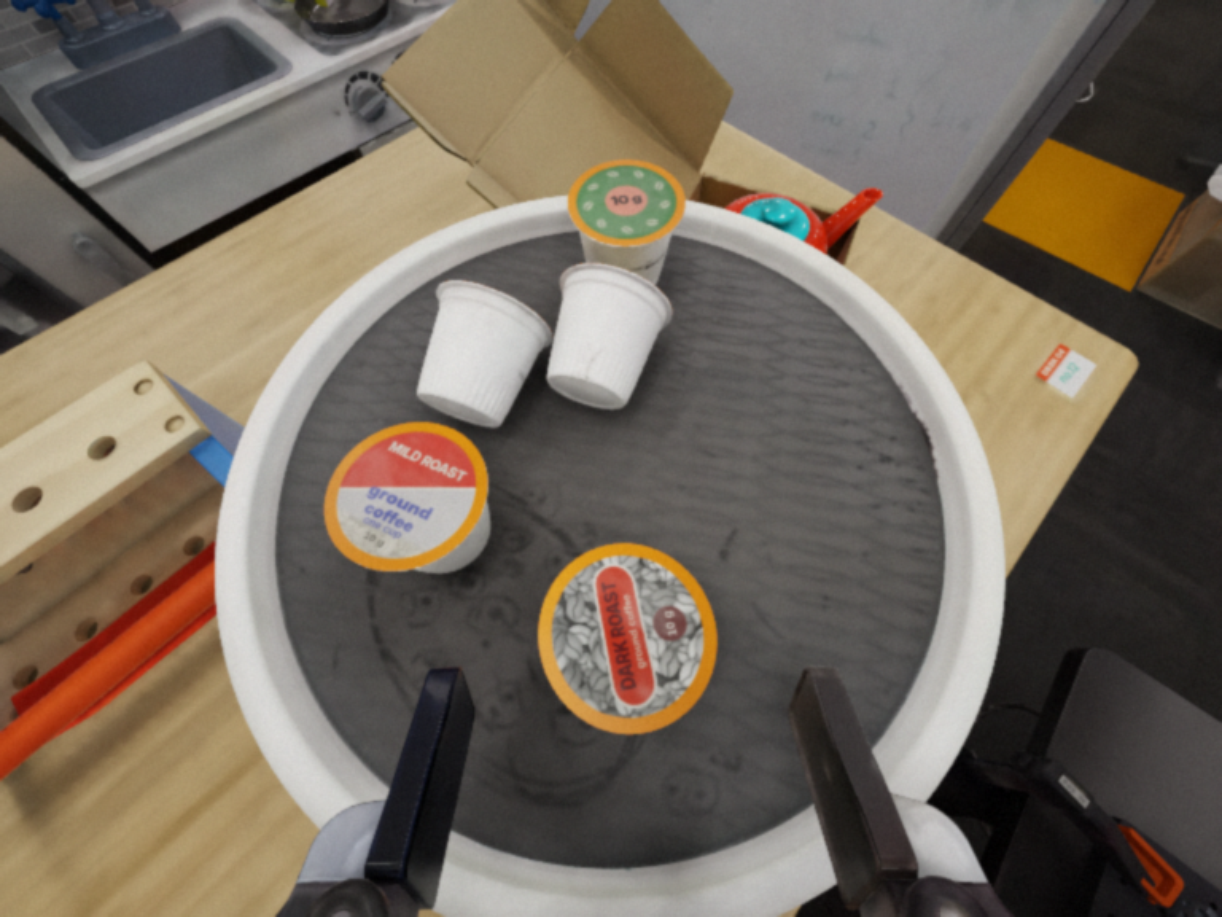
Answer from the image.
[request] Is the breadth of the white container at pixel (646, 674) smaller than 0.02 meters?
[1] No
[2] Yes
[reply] 1
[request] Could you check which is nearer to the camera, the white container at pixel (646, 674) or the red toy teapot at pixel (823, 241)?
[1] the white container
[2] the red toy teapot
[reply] 1
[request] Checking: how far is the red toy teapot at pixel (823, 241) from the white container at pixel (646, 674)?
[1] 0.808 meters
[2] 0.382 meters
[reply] 2
